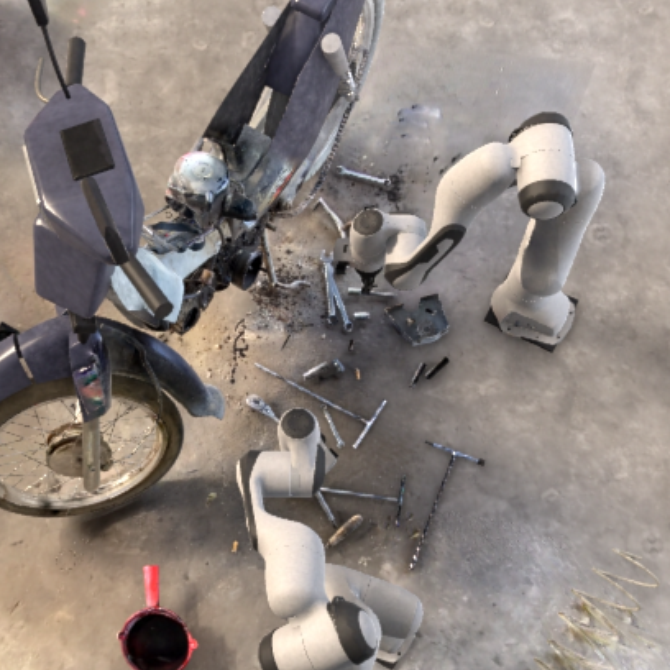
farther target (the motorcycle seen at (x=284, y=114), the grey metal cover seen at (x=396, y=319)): The grey metal cover.
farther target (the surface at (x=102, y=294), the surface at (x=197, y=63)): The surface at (x=197, y=63).
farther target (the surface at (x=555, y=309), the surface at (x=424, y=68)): The surface at (x=424, y=68).
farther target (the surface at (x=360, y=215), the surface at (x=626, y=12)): The surface at (x=626, y=12).
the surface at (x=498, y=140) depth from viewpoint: 8.5 ft.
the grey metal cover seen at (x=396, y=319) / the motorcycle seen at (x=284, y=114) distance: 2.2 ft.
